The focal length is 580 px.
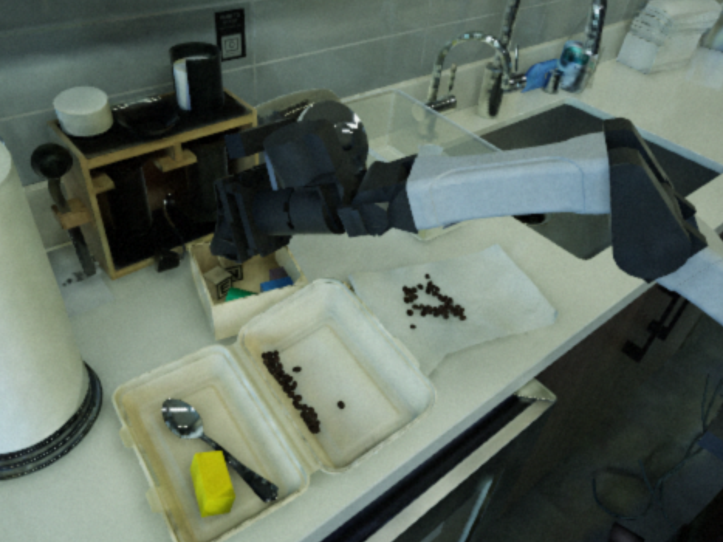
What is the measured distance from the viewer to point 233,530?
549mm

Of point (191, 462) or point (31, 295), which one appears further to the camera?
point (191, 462)

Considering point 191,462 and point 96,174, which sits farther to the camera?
point 96,174

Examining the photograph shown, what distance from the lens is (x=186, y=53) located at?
0.808 meters

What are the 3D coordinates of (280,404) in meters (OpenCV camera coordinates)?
(-0.091, 0.151, 0.650)

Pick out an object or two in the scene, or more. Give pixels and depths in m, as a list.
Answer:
- open takeout container (364, 380): 0.701 m
- white sheet (489, 282): 0.891 m
- spoon (265, 490): 0.599 m
- small chrome faucet (448, 106): 1.196 m
- large faucet spout (589, 36): 1.045 m

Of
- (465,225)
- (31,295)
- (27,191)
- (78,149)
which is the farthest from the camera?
(465,225)

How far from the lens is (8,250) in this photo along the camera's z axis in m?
0.469

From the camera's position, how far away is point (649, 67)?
1.605 m

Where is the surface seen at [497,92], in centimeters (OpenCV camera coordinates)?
(30.4, -39.9, 128.2)

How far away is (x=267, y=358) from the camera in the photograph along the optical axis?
737 mm

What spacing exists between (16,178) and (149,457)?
1.008ft

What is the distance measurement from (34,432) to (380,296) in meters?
0.456

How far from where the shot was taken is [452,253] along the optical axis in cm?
94.0

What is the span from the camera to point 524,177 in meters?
0.522

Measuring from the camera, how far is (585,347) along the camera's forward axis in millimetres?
1007

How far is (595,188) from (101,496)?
22.28 inches

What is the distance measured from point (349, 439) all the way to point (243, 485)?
0.125 metres
